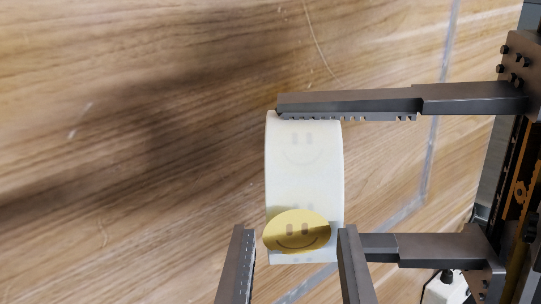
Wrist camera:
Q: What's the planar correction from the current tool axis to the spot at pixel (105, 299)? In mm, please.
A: left: 127, down: 121
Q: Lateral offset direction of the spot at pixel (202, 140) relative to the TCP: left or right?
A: left
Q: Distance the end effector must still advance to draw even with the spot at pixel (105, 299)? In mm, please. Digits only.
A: 94
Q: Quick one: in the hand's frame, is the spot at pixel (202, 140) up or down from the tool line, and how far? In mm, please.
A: down: 32
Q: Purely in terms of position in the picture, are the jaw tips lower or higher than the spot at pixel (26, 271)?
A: higher
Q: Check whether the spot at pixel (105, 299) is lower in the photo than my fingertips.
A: yes
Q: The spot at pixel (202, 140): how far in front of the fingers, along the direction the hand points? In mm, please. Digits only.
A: 157
